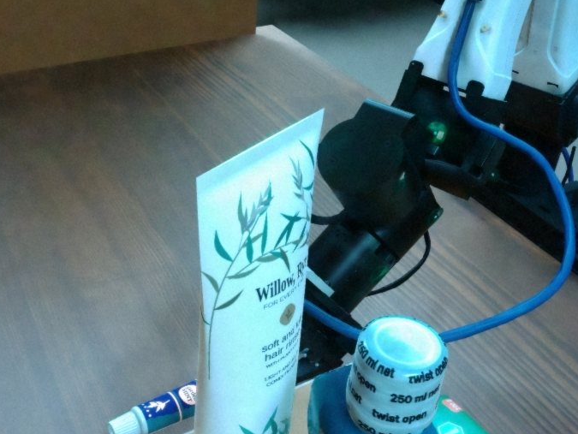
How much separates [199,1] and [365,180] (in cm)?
75.2

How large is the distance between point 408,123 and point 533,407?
10.74 inches

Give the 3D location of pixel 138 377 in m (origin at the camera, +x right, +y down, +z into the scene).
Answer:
(-0.121, 0.128, 0.598)

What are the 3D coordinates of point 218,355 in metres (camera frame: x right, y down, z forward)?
(-0.030, 0.059, 0.319)

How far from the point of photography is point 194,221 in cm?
78.3

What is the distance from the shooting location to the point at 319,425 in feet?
0.948

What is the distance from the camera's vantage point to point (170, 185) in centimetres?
83.6

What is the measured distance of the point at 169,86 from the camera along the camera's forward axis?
1042 millimetres

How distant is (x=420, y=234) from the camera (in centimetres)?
55.9

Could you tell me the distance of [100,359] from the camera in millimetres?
610

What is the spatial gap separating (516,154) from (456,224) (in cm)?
9.5

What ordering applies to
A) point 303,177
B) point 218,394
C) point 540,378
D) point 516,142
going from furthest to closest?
point 540,378 > point 516,142 > point 218,394 > point 303,177

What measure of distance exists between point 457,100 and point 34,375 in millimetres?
384

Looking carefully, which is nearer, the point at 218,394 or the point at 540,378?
the point at 218,394

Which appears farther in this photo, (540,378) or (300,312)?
(540,378)

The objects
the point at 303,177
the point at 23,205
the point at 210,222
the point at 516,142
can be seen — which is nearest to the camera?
the point at 210,222

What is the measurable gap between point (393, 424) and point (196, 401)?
0.130m

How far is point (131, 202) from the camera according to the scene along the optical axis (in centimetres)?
80.2

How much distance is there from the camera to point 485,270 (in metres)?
0.756

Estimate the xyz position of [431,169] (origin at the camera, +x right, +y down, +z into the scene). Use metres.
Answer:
(0.097, -0.032, 0.519)

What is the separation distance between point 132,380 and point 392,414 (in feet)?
1.251

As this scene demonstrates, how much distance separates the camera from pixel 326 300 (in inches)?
20.56

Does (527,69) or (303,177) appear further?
(527,69)
